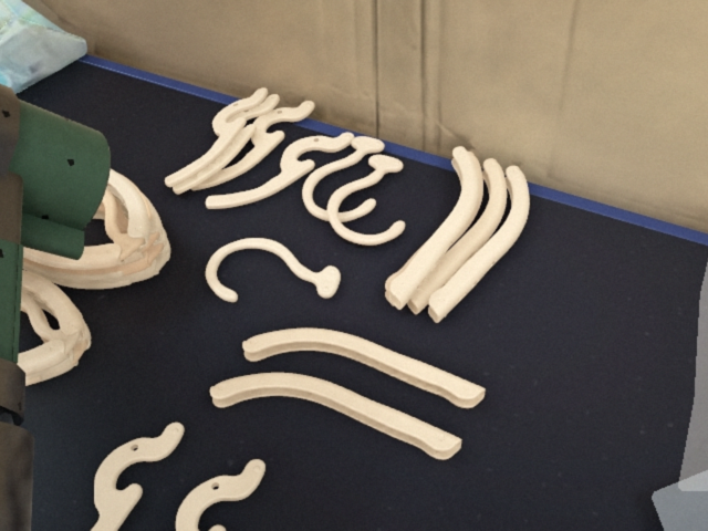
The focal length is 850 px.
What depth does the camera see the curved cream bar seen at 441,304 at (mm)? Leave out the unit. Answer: 464
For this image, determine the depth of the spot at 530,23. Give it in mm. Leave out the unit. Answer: 474
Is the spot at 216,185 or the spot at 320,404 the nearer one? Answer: spot at 320,404
